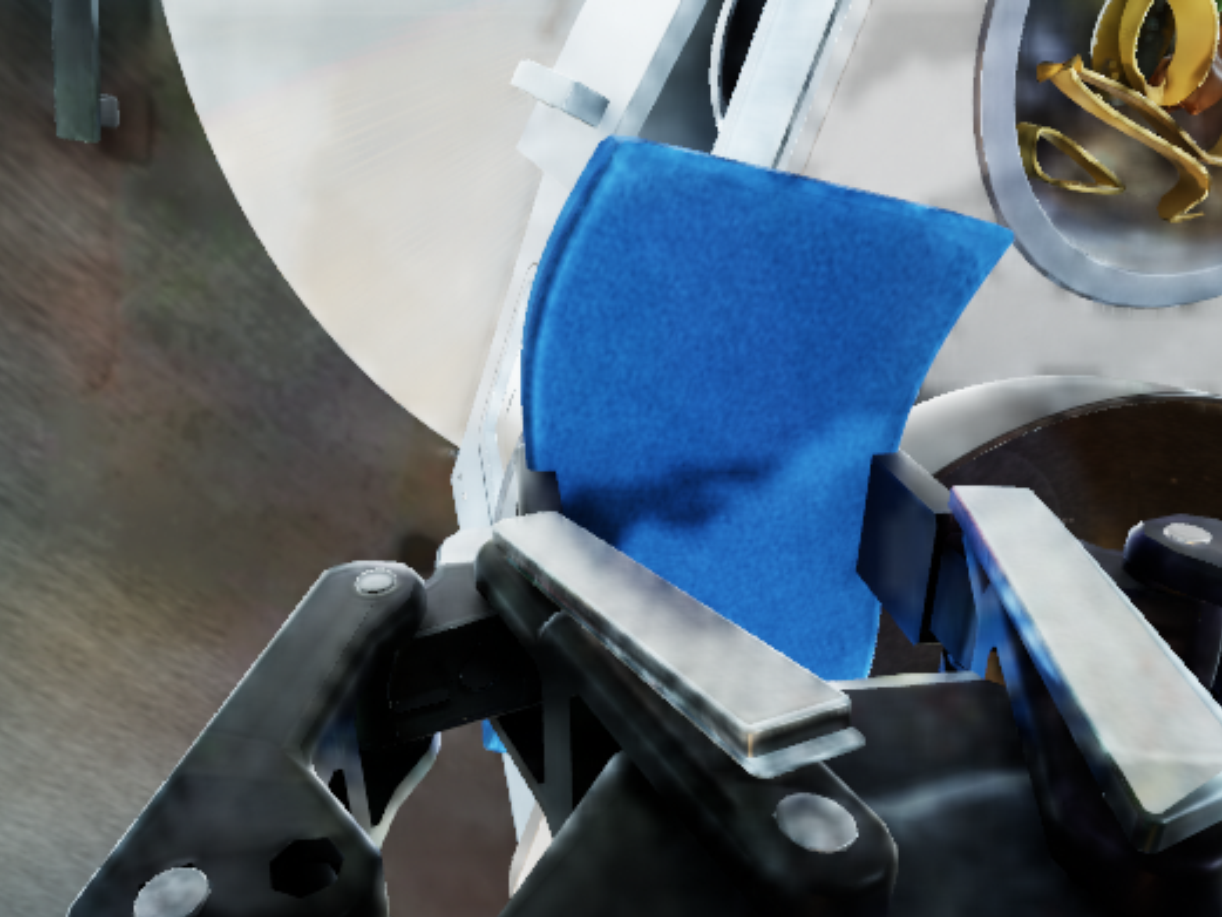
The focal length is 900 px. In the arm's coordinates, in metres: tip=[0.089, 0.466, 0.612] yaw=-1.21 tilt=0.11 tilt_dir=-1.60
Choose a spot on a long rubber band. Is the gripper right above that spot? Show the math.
Long rubber band: pixel (1190, 181)
Going straight down, the gripper lands at: (451, 146)
Offset right in the picture ~ 0.225 m
Offset up in the picture ~ 0.021 m (measured parallel to the ground, though from here the point appears below the landing spot)
Picture right, in the arm's axes = (cos(yaw), sin(yaw)) = (cos(-1.21), sin(-1.21)) = (0.353, -0.936)
Picture up, in the arm's axes = (-sin(yaw), cos(yaw)) = (0.936, 0.353)
Move = offset right * picture right + offset up * picture up = 0.225 * (0.353, -0.936) + 0.021 * (0.936, 0.353) = (0.099, -0.203) m
Goal = tip + move = (0.089, 0.466) + (0.099, -0.203) = (0.188, 0.263) m
Length of the move = sqrt(0.099**2 + (-0.203)**2) = 0.226 m
Lined up (within 0.02 m)? 0.226 >= 0.02, so no
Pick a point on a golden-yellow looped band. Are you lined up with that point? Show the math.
Golden-yellow looped band: pixel (1190, 48)
Going straight down, the gripper lands at: (451, 146)
Offset right in the picture ~ 0.210 m
Offset up in the picture ~ 0.064 m
Picture right, in the arm's axes = (cos(yaw), sin(yaw)) = (cos(-1.21), sin(-1.21)) = (0.353, -0.936)
Picture up, in the arm's axes = (-sin(yaw), cos(yaw)) = (0.936, 0.353)
Move = offset right * picture right + offset up * picture up = 0.210 * (0.353, -0.936) + 0.064 * (0.936, 0.353) = (0.134, -0.174) m
Goal = tip + move = (0.089, 0.466) + (0.134, -0.174) = (0.223, 0.292) m
Length of the move = sqrt(0.134**2 + (-0.174)**2) = 0.220 m
Lined up (within 0.02 m)? 0.220 >= 0.02, so no
